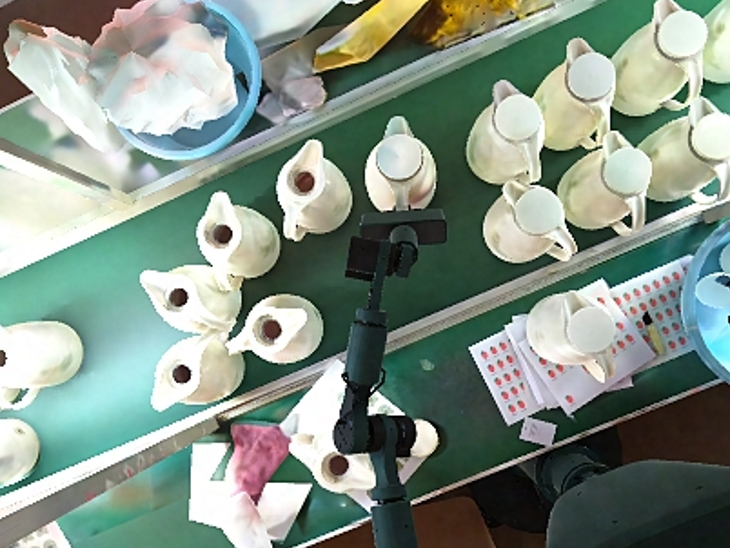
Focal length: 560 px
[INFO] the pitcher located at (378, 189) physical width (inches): 5.3
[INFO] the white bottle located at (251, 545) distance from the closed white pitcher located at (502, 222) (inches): 33.5
